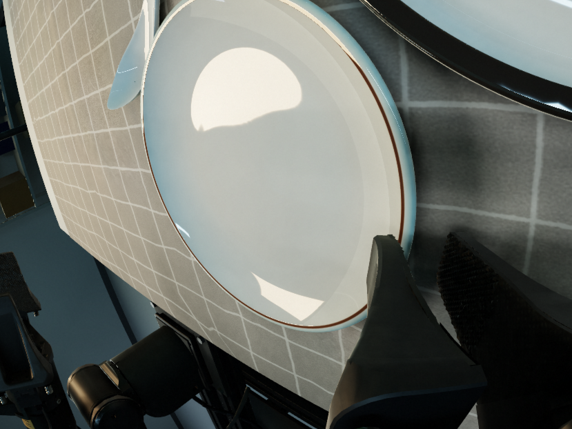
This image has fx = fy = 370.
Comparing the surface at (312, 167) with the surface at (174, 135), the object at greater depth is the surface at (174, 135).
A straight line from the plain white plate at (249, 127) to the surface at (468, 261) would be 117 mm long.
From where the picture was taken, the plain white plate at (249, 127) is about 174 mm away.
The direct distance between the surface at (203, 272) and the surface at (174, 135) works out to 118 mm.
Between the surface at (403, 157) and the surface at (21, 78), the one lying at greater depth is the surface at (21, 78).
